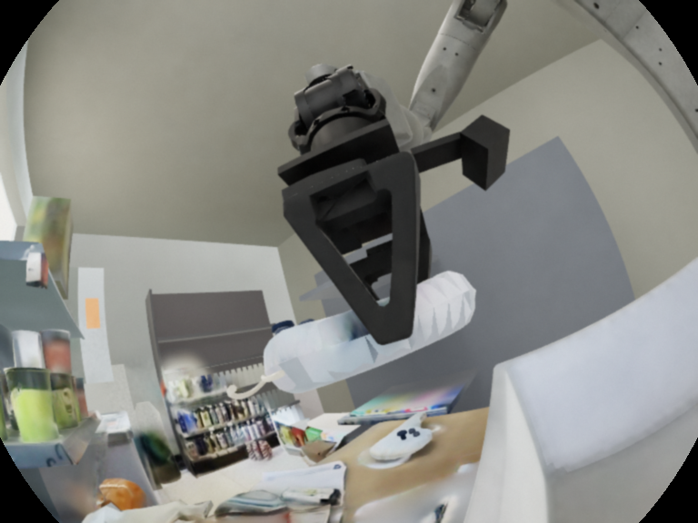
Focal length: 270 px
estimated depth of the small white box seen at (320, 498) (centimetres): 21.7
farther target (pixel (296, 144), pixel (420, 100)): pixel (420, 100)
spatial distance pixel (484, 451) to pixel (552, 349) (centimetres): 13.6
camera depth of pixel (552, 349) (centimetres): 16.4
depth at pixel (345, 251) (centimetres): 18.5
